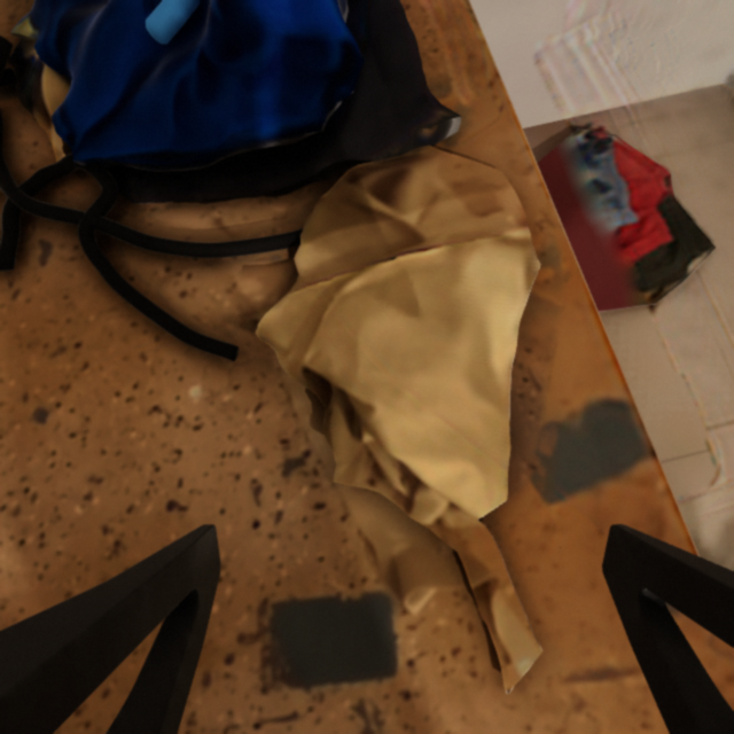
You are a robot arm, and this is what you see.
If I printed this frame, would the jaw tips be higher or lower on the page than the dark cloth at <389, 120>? lower
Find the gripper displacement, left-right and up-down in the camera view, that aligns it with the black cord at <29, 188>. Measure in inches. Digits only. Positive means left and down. 6.4, -3.3
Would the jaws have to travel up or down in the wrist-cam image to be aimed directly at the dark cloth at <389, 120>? up
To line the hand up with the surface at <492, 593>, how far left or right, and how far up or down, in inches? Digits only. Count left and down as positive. -1.5, 2.5
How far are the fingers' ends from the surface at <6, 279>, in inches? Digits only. 8.4
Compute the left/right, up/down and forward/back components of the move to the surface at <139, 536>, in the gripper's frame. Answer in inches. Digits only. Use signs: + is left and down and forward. 4.1, 1.9, 2.5
